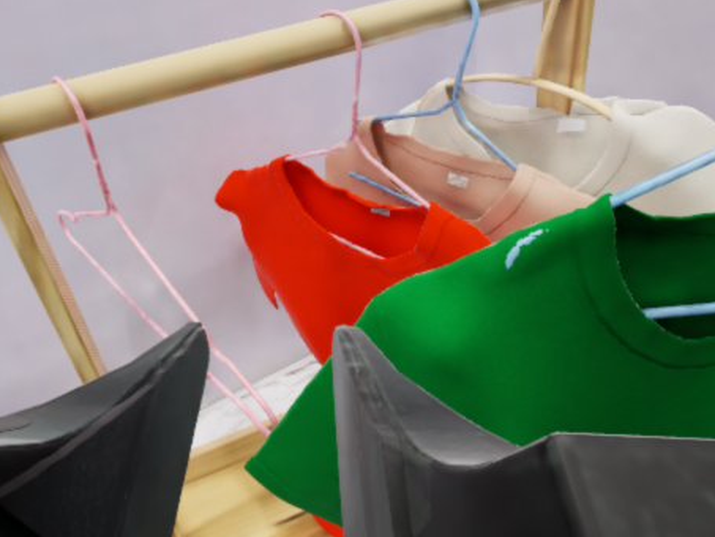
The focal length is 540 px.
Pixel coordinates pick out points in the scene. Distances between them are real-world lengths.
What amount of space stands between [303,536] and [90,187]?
1.696 ft

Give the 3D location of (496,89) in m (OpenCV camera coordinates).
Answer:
(0.220, -0.293, 0.926)

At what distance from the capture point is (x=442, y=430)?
0.08m

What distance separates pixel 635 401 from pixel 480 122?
0.39 meters

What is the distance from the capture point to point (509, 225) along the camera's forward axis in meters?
0.53

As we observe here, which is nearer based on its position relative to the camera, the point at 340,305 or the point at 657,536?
the point at 657,536

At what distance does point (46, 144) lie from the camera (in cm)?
61.2

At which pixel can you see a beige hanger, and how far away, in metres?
(501, 78), 0.554 metres

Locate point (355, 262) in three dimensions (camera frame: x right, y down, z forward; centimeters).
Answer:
(-0.5, -0.6, 56.3)

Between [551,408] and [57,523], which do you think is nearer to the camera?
[57,523]

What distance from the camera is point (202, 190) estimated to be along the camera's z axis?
75.0 cm

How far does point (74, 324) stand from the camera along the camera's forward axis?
434mm

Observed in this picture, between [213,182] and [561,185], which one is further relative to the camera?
[213,182]

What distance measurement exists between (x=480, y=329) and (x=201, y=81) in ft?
0.92

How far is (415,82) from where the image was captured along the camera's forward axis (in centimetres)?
88.5

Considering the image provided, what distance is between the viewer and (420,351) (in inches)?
10.47

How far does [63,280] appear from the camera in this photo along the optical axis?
446 mm

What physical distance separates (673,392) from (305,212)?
14.46 inches

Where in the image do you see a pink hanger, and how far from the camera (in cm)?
(79,214), 49.8 cm
